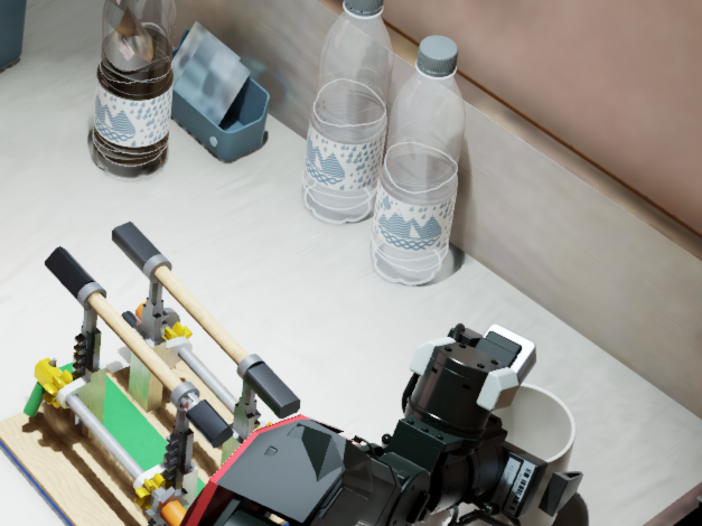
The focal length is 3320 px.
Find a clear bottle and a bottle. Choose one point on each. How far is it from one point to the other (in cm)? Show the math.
Clear bottle: at (339, 101), depth ≈ 268.9 cm
Bottle: at (125, 131), depth ≈ 275.9 cm
Difference across the image ≈ 17.6 cm
Depth difference = 275.9 - 268.9 = 7.0 cm
Distance = sqrt(difference across the image^2 + depth difference^2) = sqrt(17.6^2 + 7.0^2) = 18.9 cm
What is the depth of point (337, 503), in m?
2.120
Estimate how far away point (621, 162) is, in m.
2.608
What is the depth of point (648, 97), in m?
2.550
